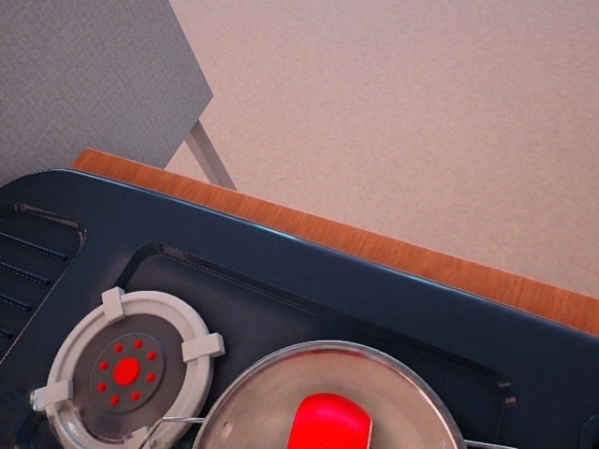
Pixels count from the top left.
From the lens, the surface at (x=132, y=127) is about 0.429 m away.
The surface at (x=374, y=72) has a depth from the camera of 1.360 m.
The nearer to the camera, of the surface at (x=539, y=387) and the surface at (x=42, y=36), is the surface at (x=539, y=387).
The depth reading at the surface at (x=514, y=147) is 1.143 m.
